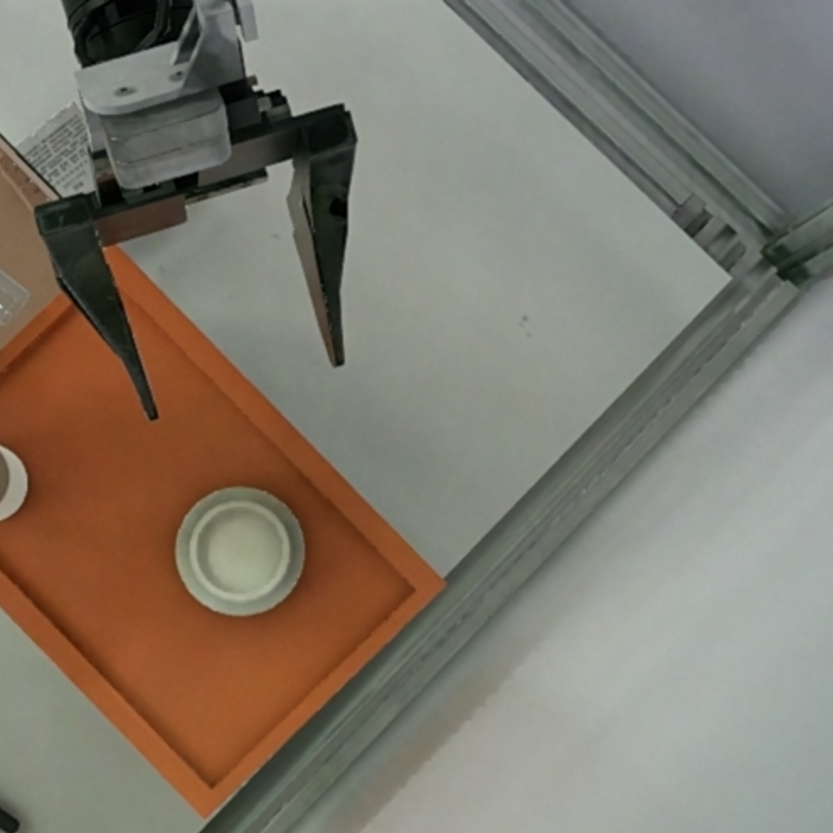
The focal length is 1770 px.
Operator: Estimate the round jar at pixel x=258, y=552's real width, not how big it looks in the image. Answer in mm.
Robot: Roughly 60 millimeters.
